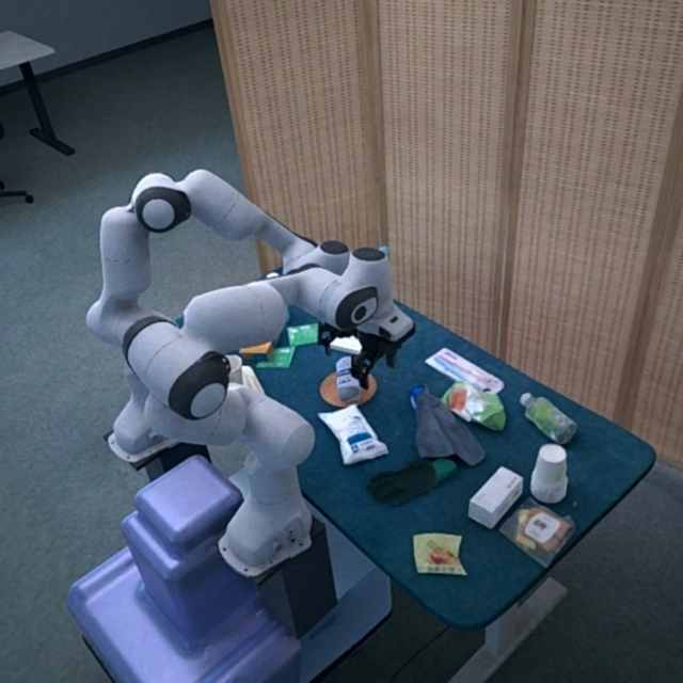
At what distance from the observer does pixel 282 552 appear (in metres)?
1.69

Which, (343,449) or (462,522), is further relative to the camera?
(343,449)

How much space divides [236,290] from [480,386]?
3.230ft

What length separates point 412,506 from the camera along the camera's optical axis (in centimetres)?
177.3

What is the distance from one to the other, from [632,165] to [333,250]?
100.0 cm

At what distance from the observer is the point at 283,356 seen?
224.1 cm

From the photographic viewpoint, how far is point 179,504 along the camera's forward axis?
1.80 metres

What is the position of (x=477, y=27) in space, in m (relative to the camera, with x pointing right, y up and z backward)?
(0.401, 0.926, -2.216)

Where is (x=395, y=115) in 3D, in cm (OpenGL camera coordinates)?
(18.0, 75.6, -251.9)

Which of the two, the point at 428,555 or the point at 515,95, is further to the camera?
the point at 515,95

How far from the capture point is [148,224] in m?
1.65

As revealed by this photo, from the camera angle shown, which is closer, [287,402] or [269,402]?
[269,402]

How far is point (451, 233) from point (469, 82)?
54.8 cm

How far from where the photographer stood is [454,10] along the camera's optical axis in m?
2.22

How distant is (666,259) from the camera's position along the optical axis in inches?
90.92

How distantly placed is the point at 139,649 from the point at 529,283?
1.70 m

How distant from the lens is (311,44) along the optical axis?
2339 millimetres
